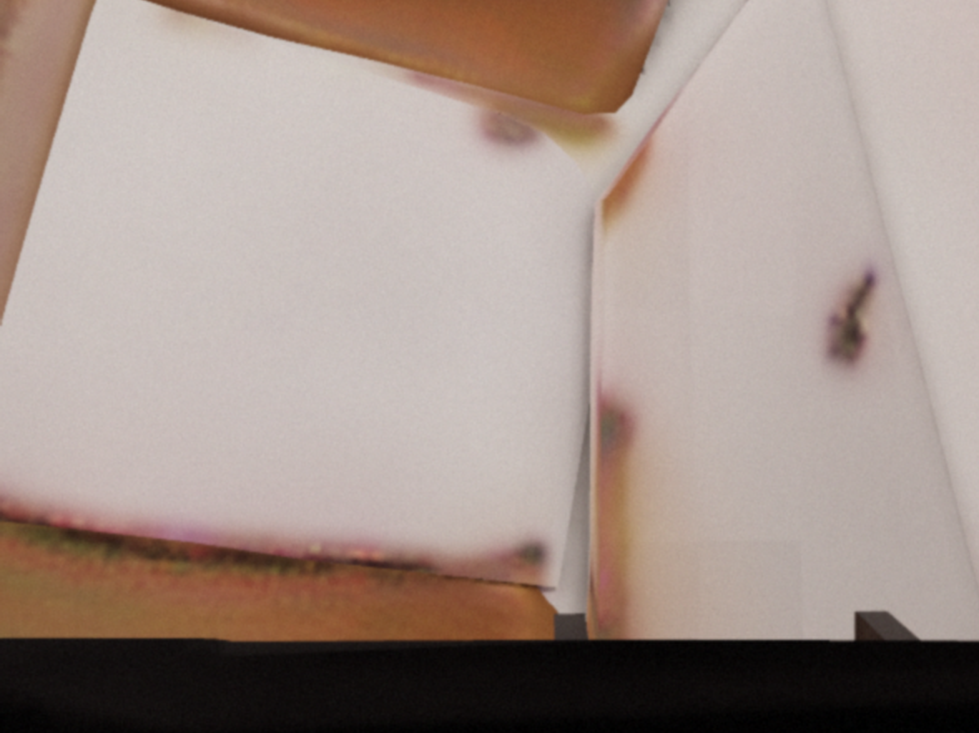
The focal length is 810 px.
<question>Relative to the gripper, how far over to the left or right is pixel (22, 454)?
(1) 9 inches to the right (2) 9 inches to the left</question>
<answer>(2)</answer>
<question>Say the move that gets the fingers lined up with the white flat panel at (738, 241).
(1) 2 inches to the right, 4 inches up (2) 2 inches to the left, 4 inches up (3) 2 inches to the left, 4 inches down (4) 2 inches to the right, 4 inches down</question>
<answer>(1)</answer>
<question>For alignment with pixel (90, 308), what lateral step should the arm take?
(1) 8 inches to the right (2) 8 inches to the left</question>
<answer>(2)</answer>
<question>Report the distance the white flat panel at (738, 241) lies ahead of the fingertips along the gripper's heading.
(1) 6 inches (2) 10 inches</question>
<answer>(1)</answer>
<question>remaining end effector advance to pixel (90, 308)?
(1) 1 inch (2) 2 inches (3) 4 inches</question>
<answer>(3)</answer>
<question>how far is pixel (90, 308) off the gripper line vertically in the hand cam
(1) 3 inches up (2) 3 inches down</question>
<answer>(1)</answer>
